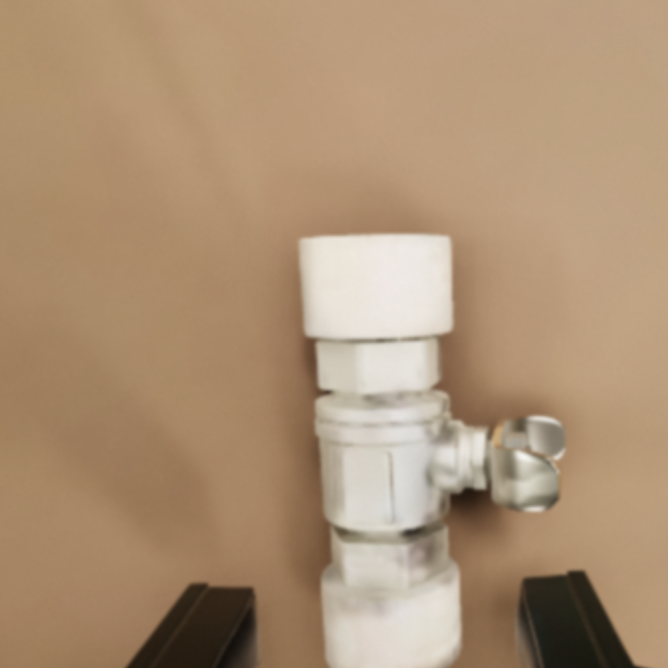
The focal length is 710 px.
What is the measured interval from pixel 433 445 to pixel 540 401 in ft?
0.127

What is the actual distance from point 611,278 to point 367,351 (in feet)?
0.223

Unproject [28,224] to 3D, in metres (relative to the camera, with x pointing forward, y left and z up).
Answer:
(0.192, 0.071, 0.024)

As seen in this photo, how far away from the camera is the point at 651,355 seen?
0.560 feet

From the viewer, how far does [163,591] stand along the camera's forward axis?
0.195 m

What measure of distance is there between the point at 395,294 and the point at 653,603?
11.4cm

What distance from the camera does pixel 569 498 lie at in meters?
0.177

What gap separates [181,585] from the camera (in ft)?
0.639

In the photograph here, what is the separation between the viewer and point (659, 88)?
0.545 feet

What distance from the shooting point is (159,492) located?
19.3 centimetres

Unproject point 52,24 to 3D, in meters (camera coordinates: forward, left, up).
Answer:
(0.187, 0.061, 0.069)

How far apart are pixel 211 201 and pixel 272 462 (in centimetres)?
6.7

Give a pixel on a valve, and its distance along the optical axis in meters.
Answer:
(387, 294), 0.147 meters

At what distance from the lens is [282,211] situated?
0.182 meters

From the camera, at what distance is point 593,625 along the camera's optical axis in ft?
0.419
